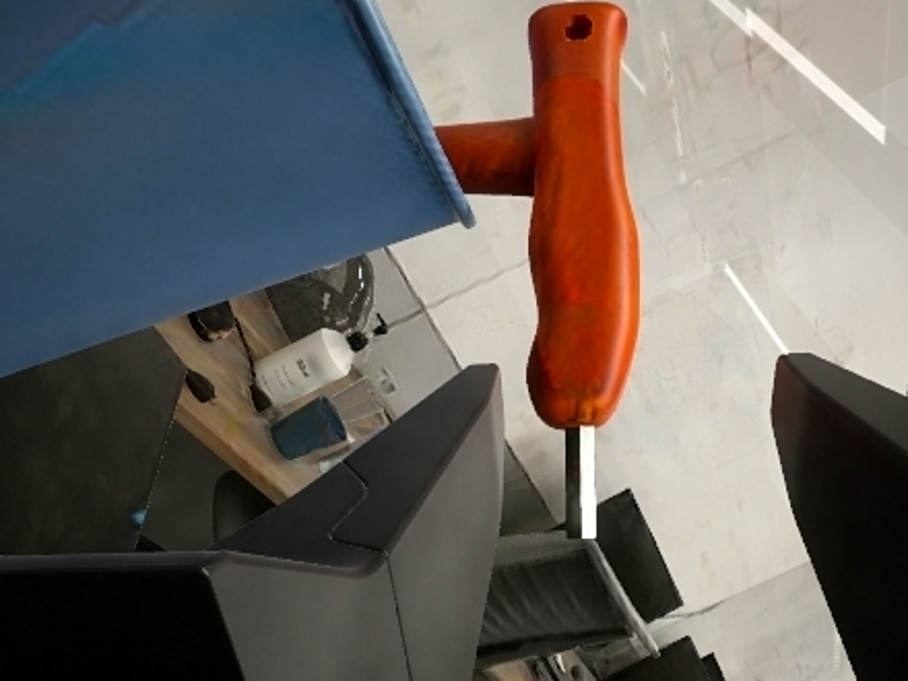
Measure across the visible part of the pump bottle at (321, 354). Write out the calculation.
Actual span ~ 7.1 cm
Endpoints: (311, 333), (334, 379)
Apparent span = sqrt((334 - 311)**2 + (379 - 333)**2) = 51 px
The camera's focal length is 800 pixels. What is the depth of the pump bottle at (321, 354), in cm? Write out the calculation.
Depth = focal length * actual span / apparent span = 800 * 7.1 / 51 = 111.4 cm
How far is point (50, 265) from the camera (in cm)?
12.9
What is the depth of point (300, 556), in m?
0.06
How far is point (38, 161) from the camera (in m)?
0.12
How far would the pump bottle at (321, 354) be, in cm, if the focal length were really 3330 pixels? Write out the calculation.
Depth = focal length * actual span / apparent span = 3330 * 7.1 / 51 = 463.6 cm
